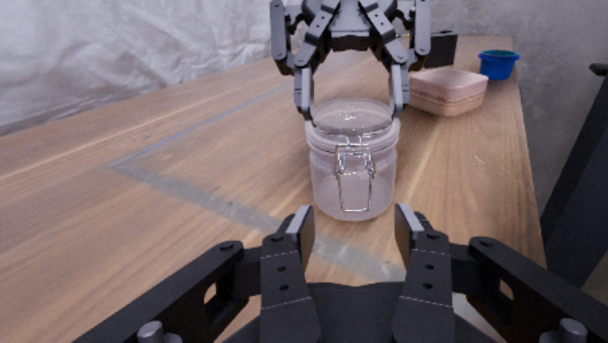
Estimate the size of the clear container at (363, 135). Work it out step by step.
Real span ≈ 10.9 cm
Edges: (352, 98), (352, 220)
Span in the image = 220 - 98 = 122 px
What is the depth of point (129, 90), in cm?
56.9
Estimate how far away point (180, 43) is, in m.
0.64
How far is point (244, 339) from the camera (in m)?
0.06
